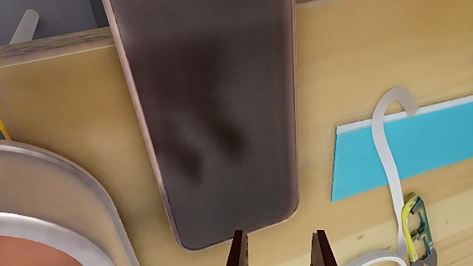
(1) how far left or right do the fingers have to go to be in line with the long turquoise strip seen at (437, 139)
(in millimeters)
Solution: 116 right
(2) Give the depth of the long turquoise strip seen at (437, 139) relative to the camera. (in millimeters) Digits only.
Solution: 280
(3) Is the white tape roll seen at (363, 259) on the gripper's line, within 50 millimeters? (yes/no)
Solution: no
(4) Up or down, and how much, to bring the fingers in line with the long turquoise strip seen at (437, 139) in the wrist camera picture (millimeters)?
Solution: 23 up
